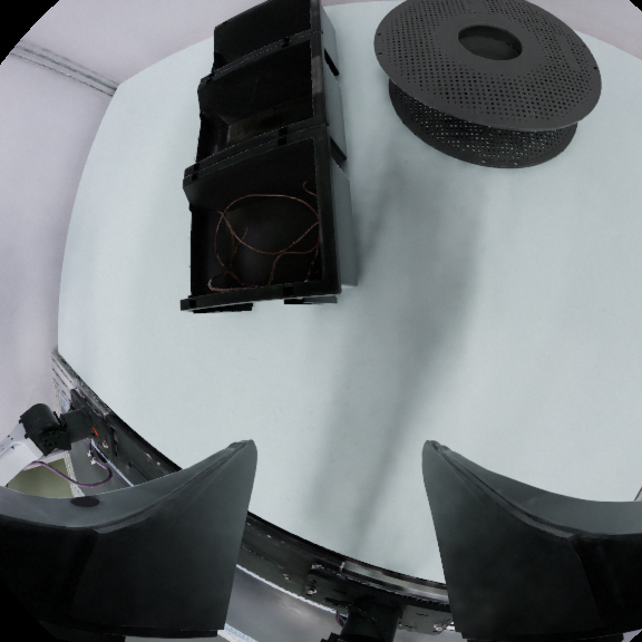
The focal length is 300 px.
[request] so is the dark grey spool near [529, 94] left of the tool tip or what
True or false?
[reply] false
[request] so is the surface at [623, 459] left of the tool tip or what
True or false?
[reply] false
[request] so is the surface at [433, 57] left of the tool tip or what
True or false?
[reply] false
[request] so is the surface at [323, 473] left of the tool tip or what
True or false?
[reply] true
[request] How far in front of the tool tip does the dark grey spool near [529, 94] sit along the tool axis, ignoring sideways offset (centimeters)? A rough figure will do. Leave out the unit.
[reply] 15
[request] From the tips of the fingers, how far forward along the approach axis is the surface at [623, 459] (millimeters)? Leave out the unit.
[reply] 6
